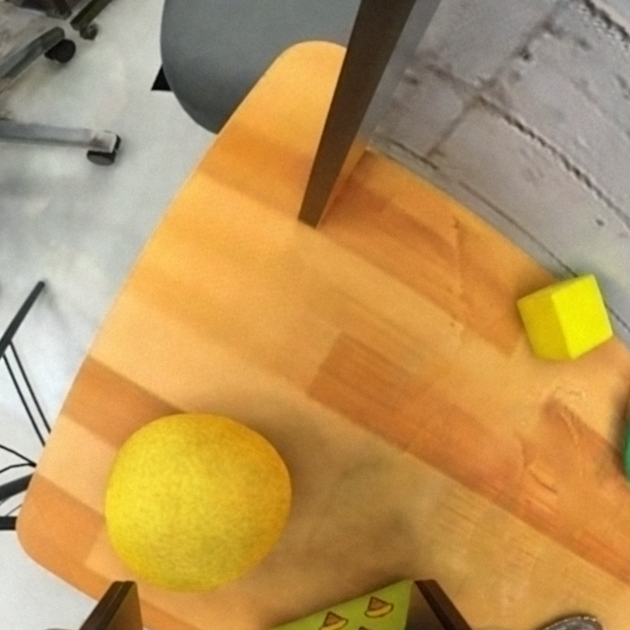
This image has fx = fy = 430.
<question>Checking: how far is the small yellow cube at (x=556, y=327) from my camera right now? (in cm) Round it.</question>
<answer>16 centimeters</answer>
<question>What's the distance to point (x=237, y=145) from the camera position? (in cm) Round it.</question>
<answer>18 centimeters</answer>
<question>Compare point (x=157, y=139) with point (x=330, y=120): which one is closer to the camera?</question>
<answer>Point (x=330, y=120)</answer>
<question>Give me the depth of point (x=565, y=339). (in cm) Round it.</question>
<answer>16 centimeters</answer>
<question>How far is point (x=65, y=205) from me, looking through this camera? (in cm) Round it.</question>
<answer>73 centimeters</answer>
<question>In this picture, how far from the camera is point (x=82, y=238)? (in cm) Round it.</question>
<answer>72 centimeters</answer>
<question>Find the distance between point (x=577, y=366) and the camera. (in cm) Round it.</question>
<answer>19 centimeters</answer>
<question>Measure the small yellow cube at (x=556, y=327) to point (x=237, y=145), straight line. (in cm) Round it.</question>
<answer>16 centimeters</answer>
